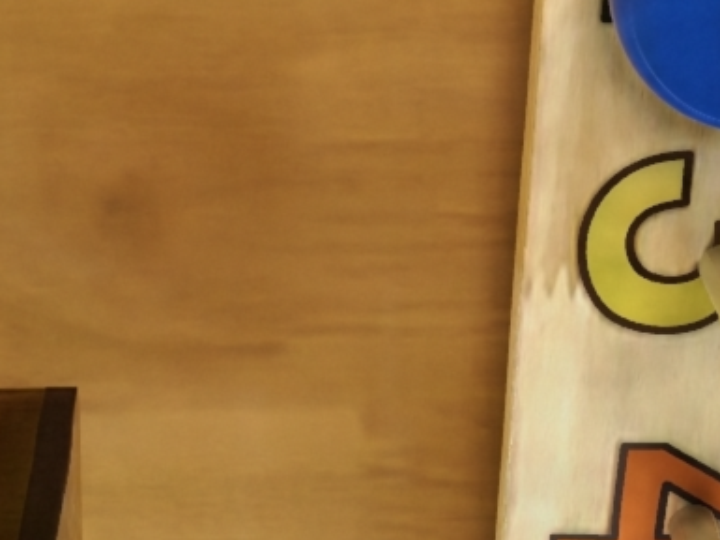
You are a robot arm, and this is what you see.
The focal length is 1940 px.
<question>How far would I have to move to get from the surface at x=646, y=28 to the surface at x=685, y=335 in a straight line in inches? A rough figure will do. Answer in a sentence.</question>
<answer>In the real scene, the surface at x=646, y=28 and the surface at x=685, y=335 are separated by 2 inches, point to point.</answer>
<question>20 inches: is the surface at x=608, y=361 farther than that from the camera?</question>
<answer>Nope.</answer>
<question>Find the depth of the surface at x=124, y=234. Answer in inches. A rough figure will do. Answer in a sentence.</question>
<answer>Along the camera's viewing axis, the surface at x=124, y=234 is 11 inches out.</answer>
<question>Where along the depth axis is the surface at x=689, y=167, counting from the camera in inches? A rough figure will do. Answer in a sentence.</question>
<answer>The surface at x=689, y=167 sits 10 inches from the camera.</answer>
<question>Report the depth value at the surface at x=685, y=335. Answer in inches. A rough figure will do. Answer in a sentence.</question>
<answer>The camera is separated from the surface at x=685, y=335 by 11 inches.</answer>
